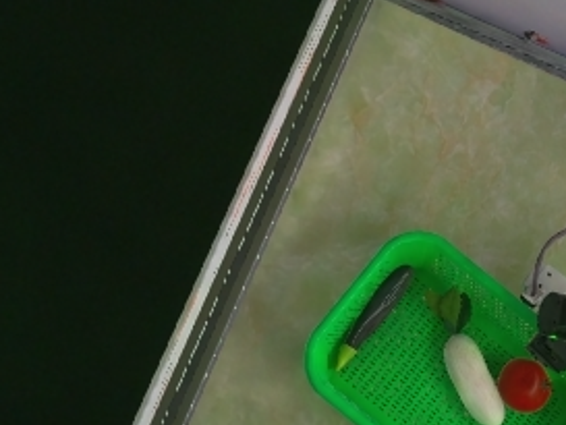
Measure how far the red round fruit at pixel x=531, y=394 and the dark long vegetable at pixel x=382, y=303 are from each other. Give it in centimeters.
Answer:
23
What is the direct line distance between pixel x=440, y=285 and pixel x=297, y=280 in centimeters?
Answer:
19
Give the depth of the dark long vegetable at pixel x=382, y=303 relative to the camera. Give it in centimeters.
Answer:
348
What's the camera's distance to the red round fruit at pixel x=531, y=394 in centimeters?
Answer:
344
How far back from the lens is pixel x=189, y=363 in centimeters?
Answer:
249
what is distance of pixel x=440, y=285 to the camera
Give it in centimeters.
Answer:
352
